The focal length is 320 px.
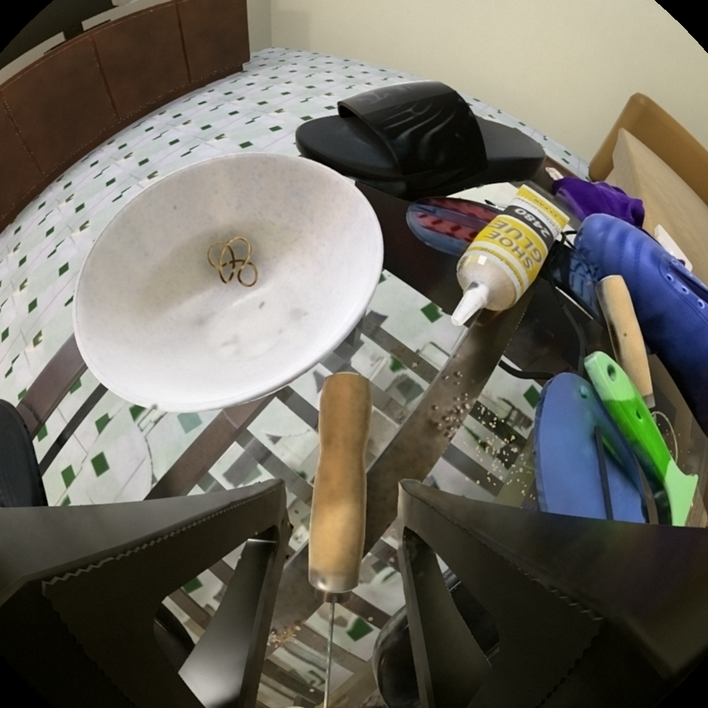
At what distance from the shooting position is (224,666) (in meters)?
0.035

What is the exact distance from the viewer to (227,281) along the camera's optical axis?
0.149 m

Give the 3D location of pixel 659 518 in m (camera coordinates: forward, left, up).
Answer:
(0.112, -0.187, -0.100)

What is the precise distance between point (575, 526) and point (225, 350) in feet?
0.471

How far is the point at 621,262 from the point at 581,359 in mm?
86

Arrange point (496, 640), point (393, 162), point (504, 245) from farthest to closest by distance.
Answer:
point (393, 162) > point (504, 245) > point (496, 640)

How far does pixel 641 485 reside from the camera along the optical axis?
126 millimetres

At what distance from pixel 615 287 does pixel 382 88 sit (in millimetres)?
216

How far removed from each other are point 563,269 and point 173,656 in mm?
316

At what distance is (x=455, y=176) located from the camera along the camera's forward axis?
19.3cm

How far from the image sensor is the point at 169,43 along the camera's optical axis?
0.831m

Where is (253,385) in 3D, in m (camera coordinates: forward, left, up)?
(0.119, 0.039, -0.012)

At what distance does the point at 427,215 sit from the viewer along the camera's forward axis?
0.622 ft

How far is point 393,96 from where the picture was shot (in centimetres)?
17.2

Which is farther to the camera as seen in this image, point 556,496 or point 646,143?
point 646,143

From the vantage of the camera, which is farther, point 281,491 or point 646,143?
point 646,143

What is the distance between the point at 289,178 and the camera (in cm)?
12.9
